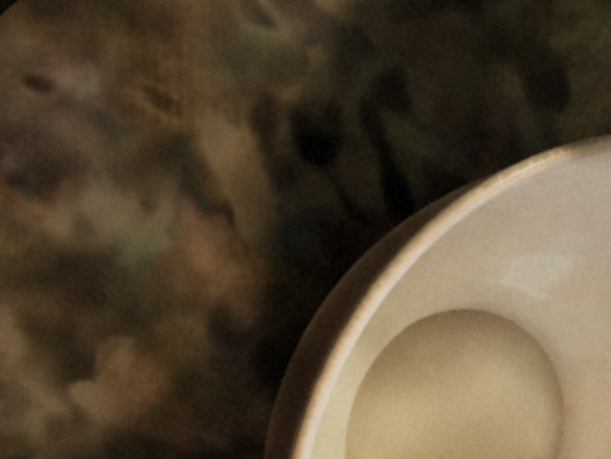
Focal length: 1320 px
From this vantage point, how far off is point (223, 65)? around 23.6 centimetres
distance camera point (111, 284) around 23.1 centimetres
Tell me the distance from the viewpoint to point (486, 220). around 22.6 centimetres
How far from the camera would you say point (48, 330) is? around 22.8 centimetres
